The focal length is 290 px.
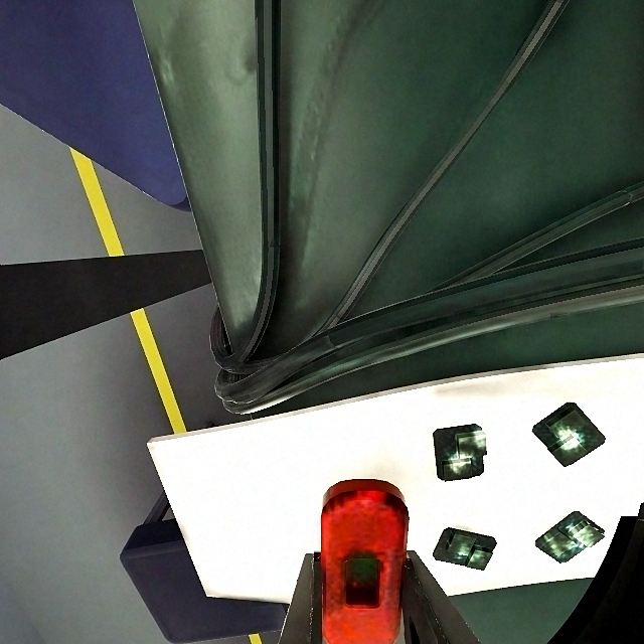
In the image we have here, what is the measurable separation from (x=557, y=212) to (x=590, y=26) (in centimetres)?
4.2

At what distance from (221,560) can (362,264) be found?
0.419 feet

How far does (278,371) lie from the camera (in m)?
0.08

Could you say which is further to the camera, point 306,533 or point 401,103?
point 306,533

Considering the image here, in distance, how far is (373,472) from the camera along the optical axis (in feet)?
0.34

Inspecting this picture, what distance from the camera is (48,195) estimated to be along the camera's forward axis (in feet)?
2.59

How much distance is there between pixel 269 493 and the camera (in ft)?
0.35

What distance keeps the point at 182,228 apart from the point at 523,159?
34.25 inches

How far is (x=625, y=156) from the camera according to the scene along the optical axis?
7.8 centimetres

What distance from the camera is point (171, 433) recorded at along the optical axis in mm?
981

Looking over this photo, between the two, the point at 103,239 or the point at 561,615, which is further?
the point at 103,239

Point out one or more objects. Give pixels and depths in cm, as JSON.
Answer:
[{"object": "circuit board", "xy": [458, 540], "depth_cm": 10.6}, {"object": "black cable", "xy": [265, 43], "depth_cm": 5.3}]

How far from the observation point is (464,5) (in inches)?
2.77

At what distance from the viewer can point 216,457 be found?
103mm

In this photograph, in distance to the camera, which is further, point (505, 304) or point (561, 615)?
point (561, 615)

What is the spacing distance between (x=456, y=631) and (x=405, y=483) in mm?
42

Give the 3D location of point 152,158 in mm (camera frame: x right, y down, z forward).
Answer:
(-217, -210, 376)

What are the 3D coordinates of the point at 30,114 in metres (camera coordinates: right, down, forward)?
(-0.361, -0.258, 0.364)
